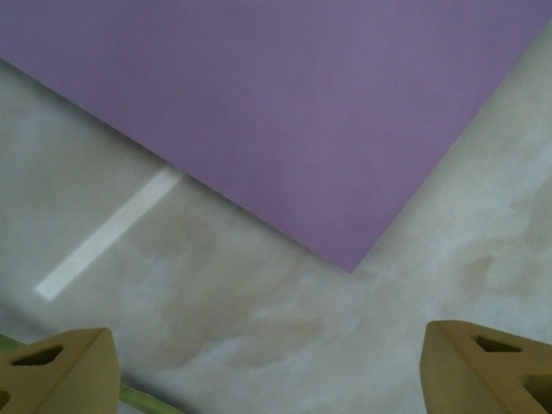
Depth reading at pixel <501, 279>, in centimeters? A rough figure will do. Reply in plain English.
About 17 cm.
What distance separates pixel <83, 175> from the camera, in centimeters? A rough figure will do. Reply in plain English.
Pixel <83, 175> sits about 15 cm away.
Checking: how far is pixel <462, 269> from pixel <161, 231>, in centimeters? A rough figure will do. Reply in plain English.
Roughly 9 cm.
distance from pixel <247, 102> to pixel <501, 279>, in centimeters? A rough figure will do. Reply in plain English.
Close to 10 cm.
How far is pixel <462, 269> from where the picture was taken, in centimeters? A rough figure will do. Reply in plain English.
I'd say 17 cm.
Where along the depth axis is pixel <161, 231>, counting from the camera, in centimeters? A rough figure will do. Reply in plain English.
It's about 16 cm away.
From the camera's point of view, is pixel <247, 102> more than 30 cm away?
No
